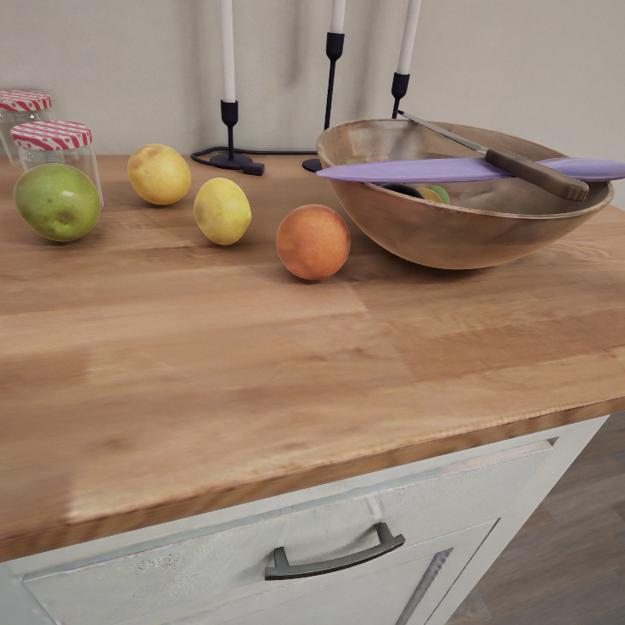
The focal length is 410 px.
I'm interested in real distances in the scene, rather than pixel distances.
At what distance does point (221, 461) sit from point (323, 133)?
0.40 meters

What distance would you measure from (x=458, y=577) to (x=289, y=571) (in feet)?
1.30

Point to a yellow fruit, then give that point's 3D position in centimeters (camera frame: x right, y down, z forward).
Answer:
(166, 169), at (-18.7, -18.2, 51.9)

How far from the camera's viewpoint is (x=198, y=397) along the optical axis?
0.30 m

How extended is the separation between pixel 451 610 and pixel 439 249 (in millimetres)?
689

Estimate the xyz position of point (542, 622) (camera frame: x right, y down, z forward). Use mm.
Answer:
(563, 758, 1006)

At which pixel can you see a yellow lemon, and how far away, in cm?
(227, 216), 45.0 cm

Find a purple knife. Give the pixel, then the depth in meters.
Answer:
[399,172], 0.401 meters

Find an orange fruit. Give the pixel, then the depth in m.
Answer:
(306,254), 0.398 m

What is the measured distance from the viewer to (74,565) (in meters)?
0.29

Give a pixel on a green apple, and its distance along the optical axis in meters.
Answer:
(71,199), 0.422 meters

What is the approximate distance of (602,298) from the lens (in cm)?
47.1

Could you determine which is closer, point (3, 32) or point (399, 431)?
point (399, 431)

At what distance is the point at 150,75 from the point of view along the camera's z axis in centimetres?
67.1

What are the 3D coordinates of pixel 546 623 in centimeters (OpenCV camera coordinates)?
(57.2, 76.1, 100.4)

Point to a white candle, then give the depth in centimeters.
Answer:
(335, 25), 62.8 centimeters

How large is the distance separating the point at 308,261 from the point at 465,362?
17.3cm

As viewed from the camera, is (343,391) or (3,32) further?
(3,32)

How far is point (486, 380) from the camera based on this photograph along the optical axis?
34.5 cm

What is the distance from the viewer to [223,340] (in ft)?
1.17

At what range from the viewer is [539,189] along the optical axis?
1.731 feet

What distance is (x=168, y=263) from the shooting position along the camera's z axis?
0.45m

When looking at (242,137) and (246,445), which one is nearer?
(246,445)
